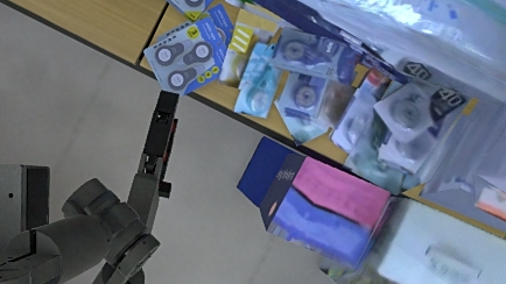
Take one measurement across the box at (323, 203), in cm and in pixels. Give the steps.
Actual span ≈ 17.7 cm
Edges: (304, 247), (338, 170)
Span in pixels = √((338 − 304)² + (247 − 170)²) = 84 px
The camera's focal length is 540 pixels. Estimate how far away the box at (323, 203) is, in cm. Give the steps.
Depth = focal length × actual span / span in pixels = 540 × 17.7 / 84 = 113.8 cm
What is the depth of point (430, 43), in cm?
99.1
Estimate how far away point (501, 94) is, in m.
1.016
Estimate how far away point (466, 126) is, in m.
1.127
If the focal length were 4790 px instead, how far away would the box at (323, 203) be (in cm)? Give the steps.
Depth = focal length × actual span / span in pixels = 4790 × 17.7 / 84 = 1009.3 cm
